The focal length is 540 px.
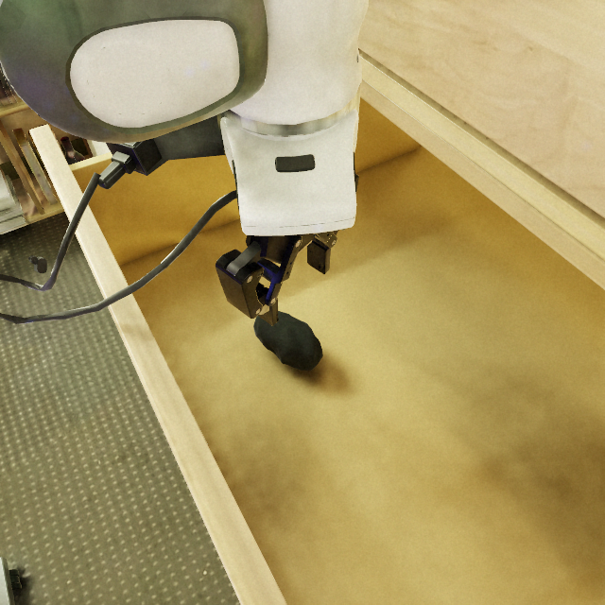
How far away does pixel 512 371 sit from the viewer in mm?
534

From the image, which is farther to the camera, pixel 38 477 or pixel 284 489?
pixel 38 477

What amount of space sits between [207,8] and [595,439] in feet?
1.558

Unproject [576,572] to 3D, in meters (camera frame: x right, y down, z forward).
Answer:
(0.213, 0.210, 0.417)

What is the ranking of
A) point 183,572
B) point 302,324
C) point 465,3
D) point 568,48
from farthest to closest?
point 183,572
point 302,324
point 465,3
point 568,48

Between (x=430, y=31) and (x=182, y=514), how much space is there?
116.2 centimetres

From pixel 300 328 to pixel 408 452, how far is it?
5.99 inches

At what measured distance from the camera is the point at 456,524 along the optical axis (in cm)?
44.3

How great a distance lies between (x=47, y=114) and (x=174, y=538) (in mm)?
1173

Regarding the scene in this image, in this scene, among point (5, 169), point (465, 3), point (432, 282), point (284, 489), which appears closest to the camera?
point (465, 3)

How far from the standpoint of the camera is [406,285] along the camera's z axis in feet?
2.008

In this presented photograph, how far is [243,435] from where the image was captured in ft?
1.637

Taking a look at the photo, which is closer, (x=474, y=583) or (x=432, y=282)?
(x=474, y=583)

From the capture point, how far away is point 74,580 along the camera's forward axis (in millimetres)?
1168

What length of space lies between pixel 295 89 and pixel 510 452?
37.2cm

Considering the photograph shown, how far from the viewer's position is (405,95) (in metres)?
0.449

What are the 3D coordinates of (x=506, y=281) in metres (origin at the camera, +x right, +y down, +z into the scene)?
(0.232, -0.024, 0.611)

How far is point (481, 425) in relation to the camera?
0.498m

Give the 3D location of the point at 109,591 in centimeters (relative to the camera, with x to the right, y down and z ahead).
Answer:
(-41.5, 62.0, 115.2)

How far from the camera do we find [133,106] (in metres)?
0.230

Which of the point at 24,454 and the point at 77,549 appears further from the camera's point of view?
the point at 24,454

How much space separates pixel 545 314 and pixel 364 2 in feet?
1.401

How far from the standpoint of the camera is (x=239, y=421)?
0.508 meters
